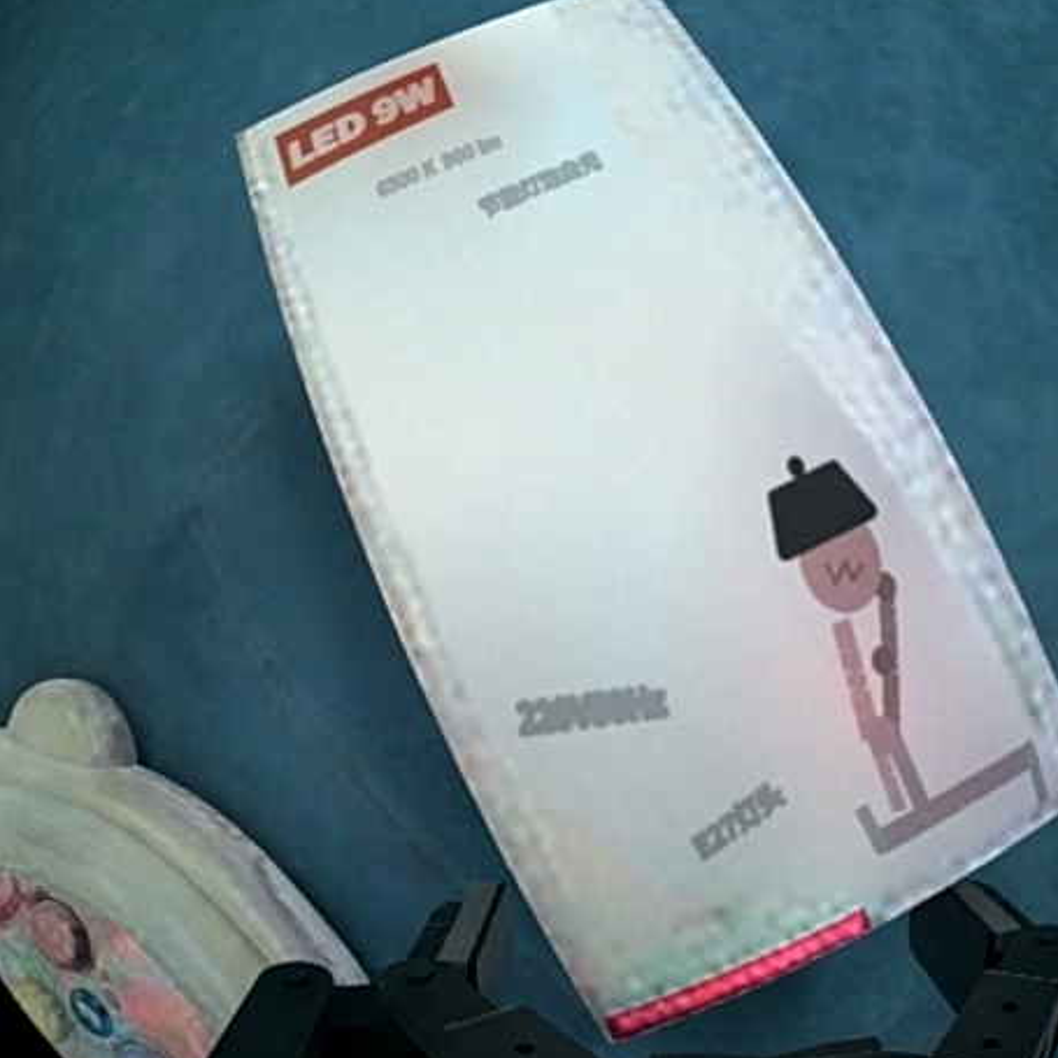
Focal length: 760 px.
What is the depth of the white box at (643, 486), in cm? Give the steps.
Real size ≈ 10.3 cm
Endpoints: (390, 613), (899, 359)
Apparent size = √((899 - 390)² + (613 - 359)²) = 569 px
Distance = focal length · real size / apparent size = 760 · 10.3 / 569 = 13.8 cm
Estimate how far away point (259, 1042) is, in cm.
7.0
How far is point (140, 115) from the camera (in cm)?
25.5
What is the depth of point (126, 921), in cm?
15.1
